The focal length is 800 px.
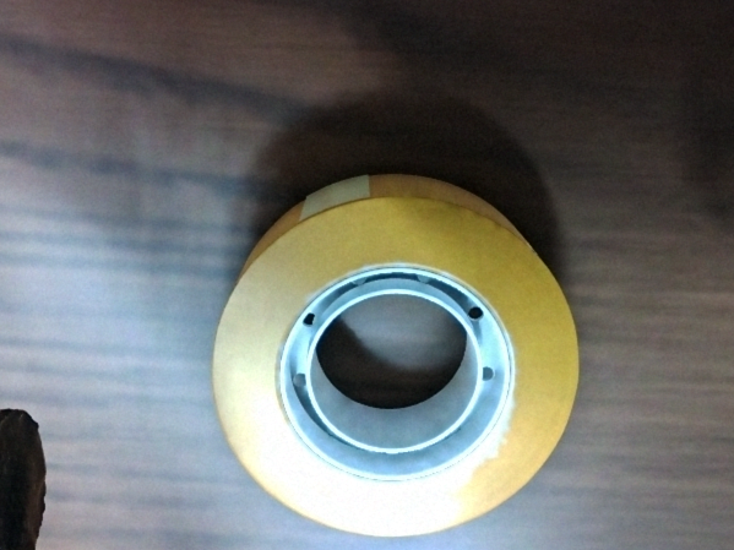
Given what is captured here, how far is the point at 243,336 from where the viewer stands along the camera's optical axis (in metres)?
0.117

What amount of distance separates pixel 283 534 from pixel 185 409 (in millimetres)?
31

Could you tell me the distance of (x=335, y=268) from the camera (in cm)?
11.4

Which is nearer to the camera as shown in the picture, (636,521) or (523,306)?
(523,306)

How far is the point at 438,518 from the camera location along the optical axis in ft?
0.415

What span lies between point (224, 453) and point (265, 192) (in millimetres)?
49

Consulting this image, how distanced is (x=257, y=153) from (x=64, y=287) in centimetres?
4.0

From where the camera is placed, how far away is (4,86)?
0.411ft

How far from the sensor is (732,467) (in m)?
0.147

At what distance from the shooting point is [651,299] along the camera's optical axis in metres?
0.137

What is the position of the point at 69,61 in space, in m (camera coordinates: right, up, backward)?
(-0.046, 0.033, -0.124)

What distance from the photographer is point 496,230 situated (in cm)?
11.3

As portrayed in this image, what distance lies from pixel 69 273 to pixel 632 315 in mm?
96

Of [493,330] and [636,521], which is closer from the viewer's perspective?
[493,330]

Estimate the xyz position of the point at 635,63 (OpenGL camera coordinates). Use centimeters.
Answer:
(4.2, 3.3, -12.5)

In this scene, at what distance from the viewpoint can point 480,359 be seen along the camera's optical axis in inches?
4.74
